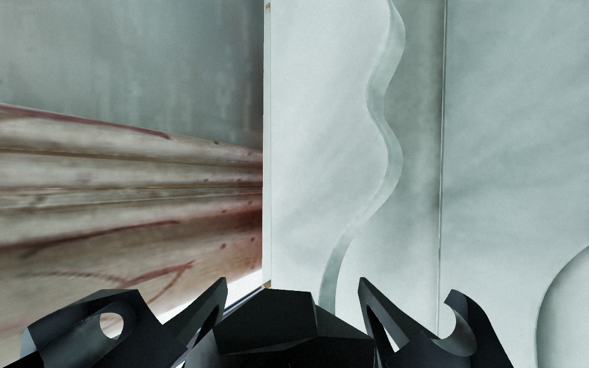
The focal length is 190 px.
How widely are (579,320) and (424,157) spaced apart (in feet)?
0.399

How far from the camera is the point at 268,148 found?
24.5 cm

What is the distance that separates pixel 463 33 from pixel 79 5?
21.93 inches

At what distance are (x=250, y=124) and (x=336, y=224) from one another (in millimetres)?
604

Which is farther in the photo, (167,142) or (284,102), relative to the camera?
(167,142)

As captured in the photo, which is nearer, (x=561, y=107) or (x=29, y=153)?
(x=561, y=107)

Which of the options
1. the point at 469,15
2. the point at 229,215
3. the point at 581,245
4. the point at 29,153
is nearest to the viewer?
the point at 581,245

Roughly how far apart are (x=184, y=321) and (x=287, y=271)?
6.2 cm

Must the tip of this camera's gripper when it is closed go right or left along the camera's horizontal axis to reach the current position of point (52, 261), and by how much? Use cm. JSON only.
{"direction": "left", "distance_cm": 31.2}

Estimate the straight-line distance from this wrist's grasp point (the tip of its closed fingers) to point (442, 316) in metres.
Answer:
0.103

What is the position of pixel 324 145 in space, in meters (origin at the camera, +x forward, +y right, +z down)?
(0.104, 0.016, -0.020)

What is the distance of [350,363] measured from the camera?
0.050 feet

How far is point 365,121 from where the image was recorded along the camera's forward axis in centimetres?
8.8

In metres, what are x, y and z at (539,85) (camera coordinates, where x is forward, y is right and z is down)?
(0.105, 0.132, -0.053)

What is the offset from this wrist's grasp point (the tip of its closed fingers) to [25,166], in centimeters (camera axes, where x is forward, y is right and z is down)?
(11.5, -33.4, -8.7)

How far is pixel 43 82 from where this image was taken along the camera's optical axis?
0.975 ft

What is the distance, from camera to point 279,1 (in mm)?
128

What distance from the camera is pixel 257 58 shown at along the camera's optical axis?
2.224 feet

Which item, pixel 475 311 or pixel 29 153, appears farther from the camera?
pixel 29 153

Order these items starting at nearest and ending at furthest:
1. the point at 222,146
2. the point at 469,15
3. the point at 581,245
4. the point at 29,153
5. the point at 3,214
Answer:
the point at 581,245, the point at 469,15, the point at 3,214, the point at 29,153, the point at 222,146

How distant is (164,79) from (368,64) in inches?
20.02

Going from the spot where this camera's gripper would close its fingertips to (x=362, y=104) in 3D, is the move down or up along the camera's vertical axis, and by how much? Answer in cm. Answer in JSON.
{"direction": "up", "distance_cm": 10.2}

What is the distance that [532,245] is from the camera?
0.351 ft

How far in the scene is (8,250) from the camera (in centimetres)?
24.3

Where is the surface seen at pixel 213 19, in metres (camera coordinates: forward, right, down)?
(0.543, -0.225, -0.458)

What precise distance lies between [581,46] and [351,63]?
117 millimetres

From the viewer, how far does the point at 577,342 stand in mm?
110
